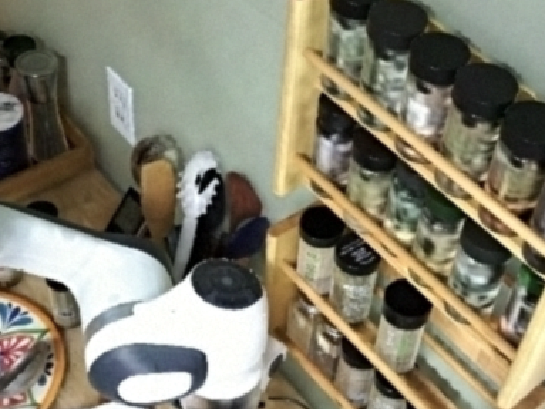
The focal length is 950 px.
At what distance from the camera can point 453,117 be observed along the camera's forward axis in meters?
0.718

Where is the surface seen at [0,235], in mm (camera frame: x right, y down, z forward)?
(-235, 27, 849)

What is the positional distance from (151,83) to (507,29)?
687 millimetres

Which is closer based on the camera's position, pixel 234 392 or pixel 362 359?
pixel 234 392

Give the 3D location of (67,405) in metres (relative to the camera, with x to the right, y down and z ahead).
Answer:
(-0.277, 0.273, 1.322)

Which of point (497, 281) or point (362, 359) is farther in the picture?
point (362, 359)

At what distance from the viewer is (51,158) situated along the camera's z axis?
1.558m

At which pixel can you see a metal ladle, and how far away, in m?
(39, 352), 1.275 m

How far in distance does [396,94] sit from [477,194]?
0.119m

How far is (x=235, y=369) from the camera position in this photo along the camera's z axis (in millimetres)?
939

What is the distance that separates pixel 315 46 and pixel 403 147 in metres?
0.125

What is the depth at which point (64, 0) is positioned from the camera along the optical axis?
1.443 metres

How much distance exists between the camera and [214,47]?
1130 mm

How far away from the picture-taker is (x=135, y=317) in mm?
908

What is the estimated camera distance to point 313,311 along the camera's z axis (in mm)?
1082

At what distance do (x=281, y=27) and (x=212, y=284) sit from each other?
28.3 centimetres

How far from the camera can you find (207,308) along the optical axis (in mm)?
890
